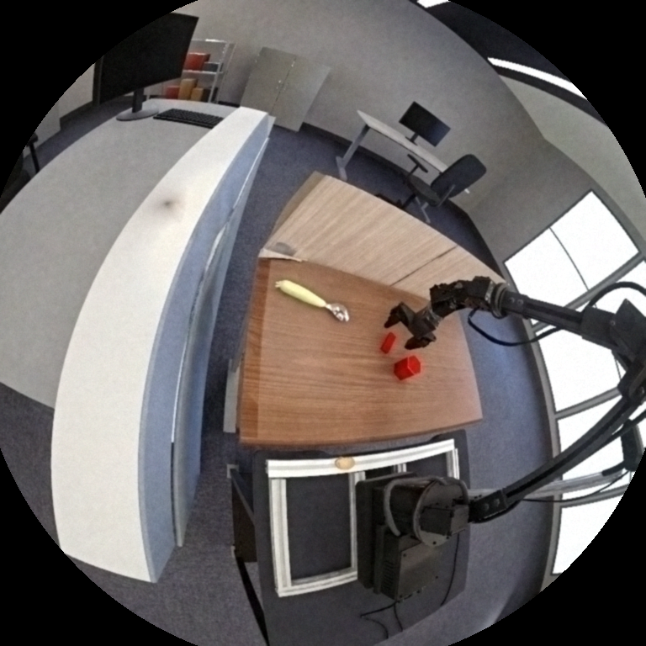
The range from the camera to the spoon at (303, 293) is 16.4 inches.
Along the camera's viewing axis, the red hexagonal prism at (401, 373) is 16.8 inches out.
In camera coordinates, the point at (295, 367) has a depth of 14.3 inches.
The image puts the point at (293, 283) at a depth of 16.4 inches.
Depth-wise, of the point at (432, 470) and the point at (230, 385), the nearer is the point at (432, 470).
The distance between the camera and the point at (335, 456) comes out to 13.3 inches.
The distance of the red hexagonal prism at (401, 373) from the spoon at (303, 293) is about 9.2 inches.
